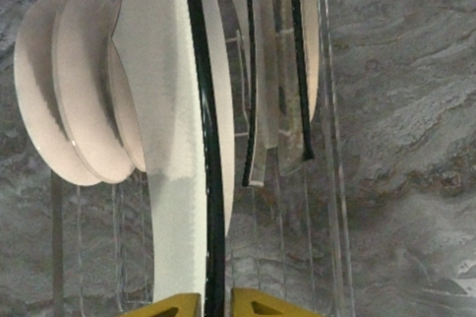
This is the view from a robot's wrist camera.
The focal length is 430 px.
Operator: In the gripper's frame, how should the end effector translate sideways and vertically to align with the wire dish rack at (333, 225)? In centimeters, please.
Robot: 9.1 to the right and 13.3 down
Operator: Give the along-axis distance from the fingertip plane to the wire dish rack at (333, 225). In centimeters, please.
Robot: 21.3
